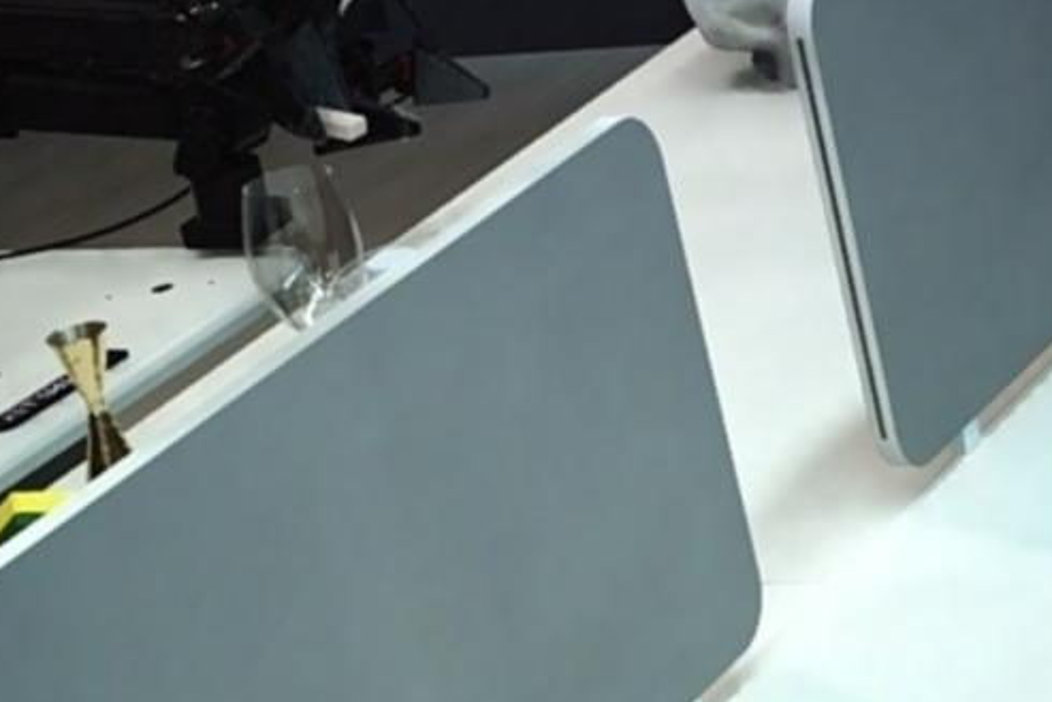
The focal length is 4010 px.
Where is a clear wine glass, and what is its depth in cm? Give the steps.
Position in the image: (295, 280)
Opposite edges: (247, 264), (358, 227)
Size in pixels = sqrt((358 - 247)^2 + (264 - 227)^2) = 117 px
Physical size: about 7.9 cm
Distance = focal length * physical size / size in pixels = 4010 * 7.9 / 117 = 270.8 cm
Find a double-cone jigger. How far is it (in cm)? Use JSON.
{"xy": [84, 342], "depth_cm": 274.6}
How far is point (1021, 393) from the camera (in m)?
2.61
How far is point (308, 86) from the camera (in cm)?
267.5
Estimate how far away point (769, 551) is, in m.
2.46
